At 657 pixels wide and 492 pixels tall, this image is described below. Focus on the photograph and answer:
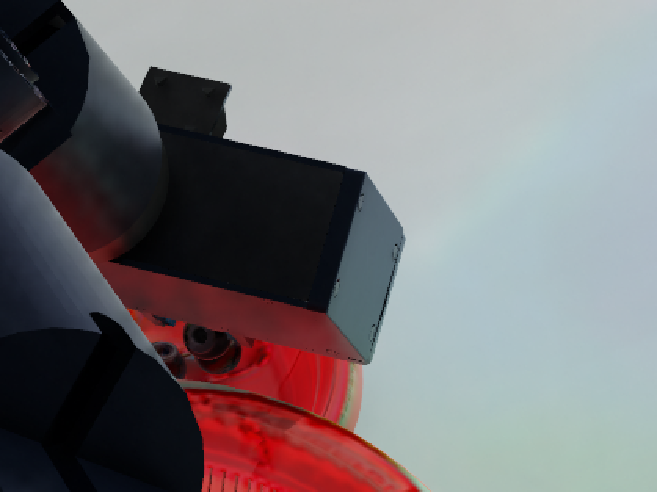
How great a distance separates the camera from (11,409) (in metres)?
0.714

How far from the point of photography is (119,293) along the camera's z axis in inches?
42.14

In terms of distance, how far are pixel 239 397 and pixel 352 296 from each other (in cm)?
5.5

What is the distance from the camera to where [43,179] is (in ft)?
3.055

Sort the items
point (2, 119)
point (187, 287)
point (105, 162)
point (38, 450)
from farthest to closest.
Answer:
1. point (187, 287)
2. point (105, 162)
3. point (2, 119)
4. point (38, 450)

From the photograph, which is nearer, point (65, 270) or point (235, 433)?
point (65, 270)

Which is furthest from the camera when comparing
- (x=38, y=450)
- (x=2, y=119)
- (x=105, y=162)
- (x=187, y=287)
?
(x=187, y=287)

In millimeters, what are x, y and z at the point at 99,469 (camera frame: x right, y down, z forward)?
(-46, 45, 725)

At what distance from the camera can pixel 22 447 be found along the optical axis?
28.01 inches

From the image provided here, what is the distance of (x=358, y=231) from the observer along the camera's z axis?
102.1 cm

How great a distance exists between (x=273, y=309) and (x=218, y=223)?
30mm

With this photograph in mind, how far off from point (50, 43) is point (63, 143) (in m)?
0.027

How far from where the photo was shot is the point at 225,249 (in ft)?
3.331

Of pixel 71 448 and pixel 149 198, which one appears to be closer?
pixel 71 448

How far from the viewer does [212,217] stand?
3.341 feet

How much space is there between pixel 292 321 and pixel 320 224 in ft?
0.122

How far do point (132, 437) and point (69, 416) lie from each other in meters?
0.018

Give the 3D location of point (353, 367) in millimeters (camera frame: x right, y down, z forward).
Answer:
(8, 40, 1179)

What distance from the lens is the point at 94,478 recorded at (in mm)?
717

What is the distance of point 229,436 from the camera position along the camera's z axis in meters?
1.060

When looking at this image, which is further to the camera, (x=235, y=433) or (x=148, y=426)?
(x=235, y=433)

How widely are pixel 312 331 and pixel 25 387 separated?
0.333 m

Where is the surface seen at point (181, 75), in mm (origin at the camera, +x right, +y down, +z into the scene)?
(-46, -53, 1108)
